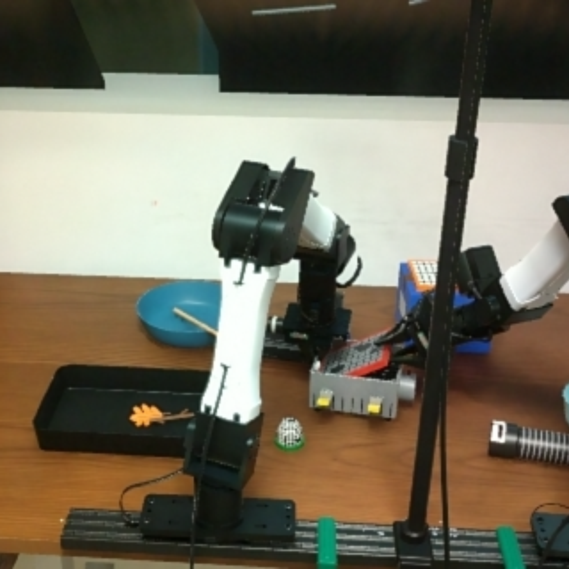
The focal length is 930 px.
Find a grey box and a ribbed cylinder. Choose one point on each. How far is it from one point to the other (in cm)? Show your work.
Grey box: at (372, 395), depth ≈ 144.2 cm
Ribbed cylinder: at (520, 445), depth ≈ 135.5 cm
Gap in the image plane ≈ 21.1 cm
Depth gap = 144.2 - 135.5 = 8.7 cm
Straight-line distance = √(gap in the image plane² + depth gap²) = √(21.1² + 8.7²) = 22.8 cm
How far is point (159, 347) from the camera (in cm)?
167.4
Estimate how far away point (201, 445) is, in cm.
115.8
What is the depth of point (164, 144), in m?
1.80
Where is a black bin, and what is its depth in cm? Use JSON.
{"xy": [98, 402], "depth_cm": 150.8}
